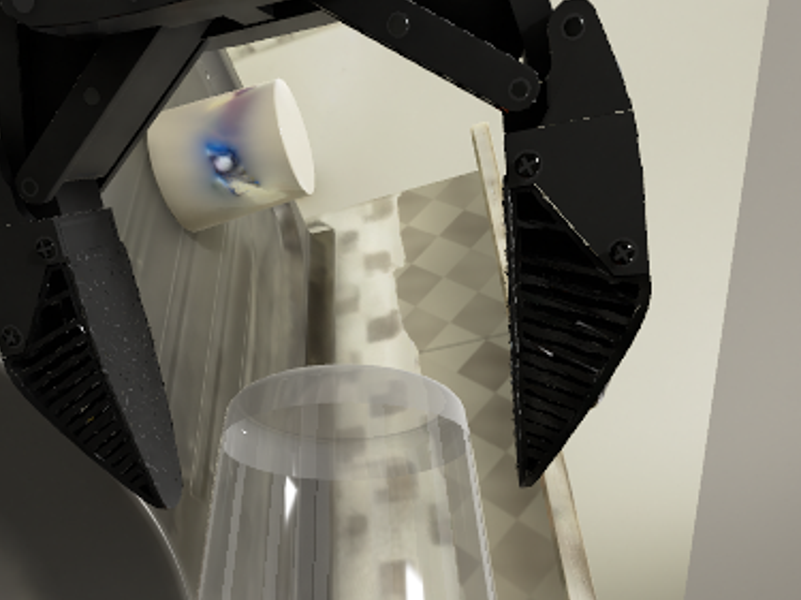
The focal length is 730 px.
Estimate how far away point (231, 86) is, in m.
0.604
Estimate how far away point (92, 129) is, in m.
0.154
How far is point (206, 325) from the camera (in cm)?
48.7
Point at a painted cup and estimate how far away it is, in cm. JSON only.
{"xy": [206, 144], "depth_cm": 44.0}
